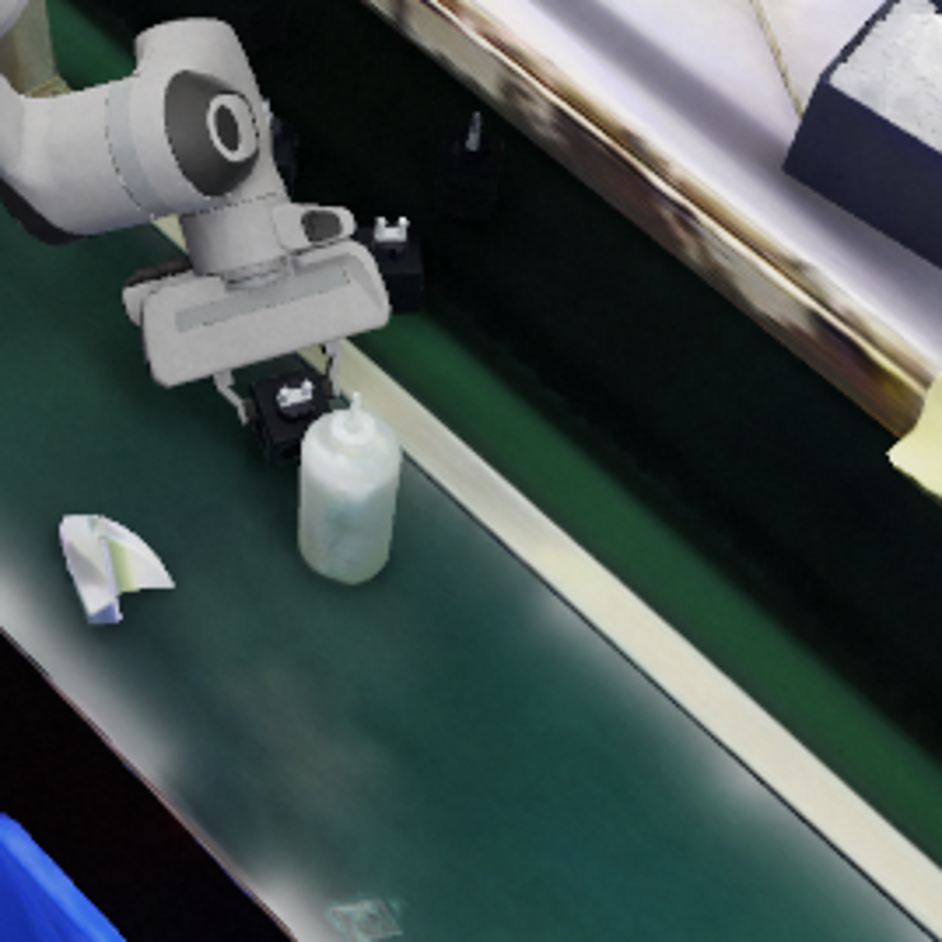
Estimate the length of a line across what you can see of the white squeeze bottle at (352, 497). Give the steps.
Physical size ≈ 7.1 cm
Endpoints: (301, 495), (395, 499)
Size in pixels = √((395 - 301)² + (499 - 495)²) = 94 px
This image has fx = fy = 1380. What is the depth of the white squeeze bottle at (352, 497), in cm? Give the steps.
Depth = focal length × physical size / size in pixels = 1380 × 7.1 / 94 = 104.2 cm
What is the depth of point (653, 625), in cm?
116.6
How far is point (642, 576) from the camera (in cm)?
119.2
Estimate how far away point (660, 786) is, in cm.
110.9
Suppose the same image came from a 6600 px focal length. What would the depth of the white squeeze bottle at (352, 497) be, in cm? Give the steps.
Depth = focal length × physical size / size in pixels = 6600 × 7.1 / 94 = 498.5 cm
